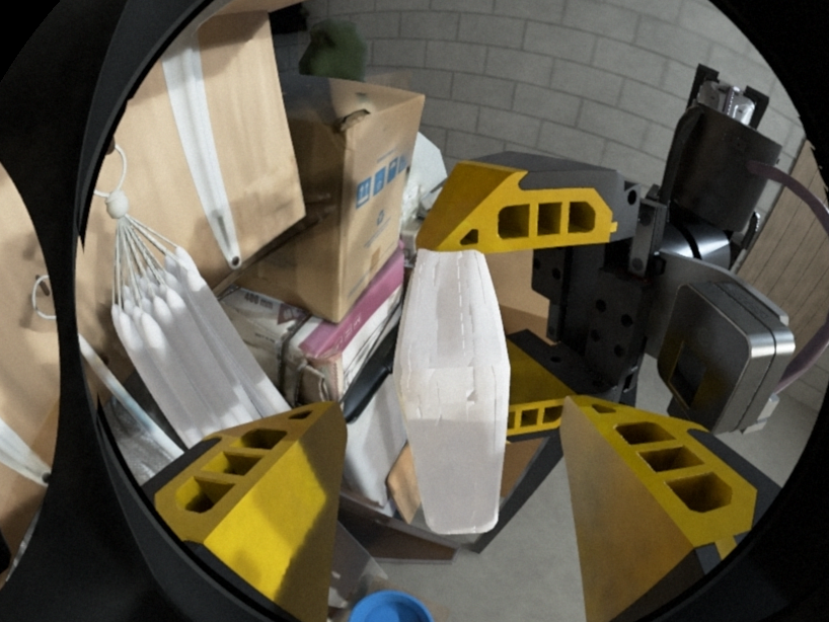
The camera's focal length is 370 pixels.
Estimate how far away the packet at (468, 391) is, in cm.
7.3
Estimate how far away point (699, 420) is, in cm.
10.3
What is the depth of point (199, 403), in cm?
15.6
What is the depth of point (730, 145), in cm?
12.4
